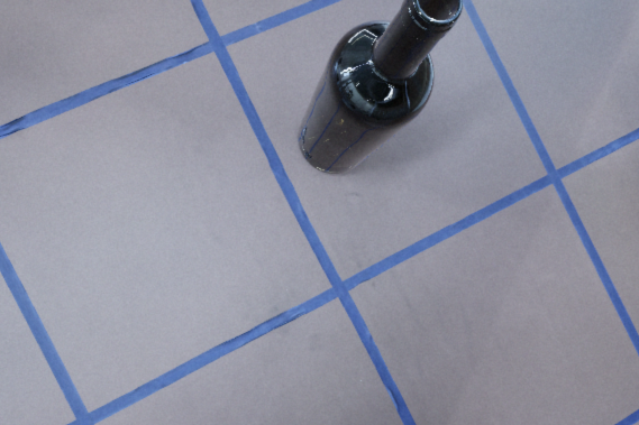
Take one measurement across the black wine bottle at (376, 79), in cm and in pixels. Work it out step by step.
Actual size ≈ 7.0 cm
Edge pixels: (329, 58), (427, 101)
Size in the image = sqrt((427 - 329)^2 + (101 - 58)^2) = 107 px
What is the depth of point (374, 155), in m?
0.563
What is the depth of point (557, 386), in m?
0.580
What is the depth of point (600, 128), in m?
0.611
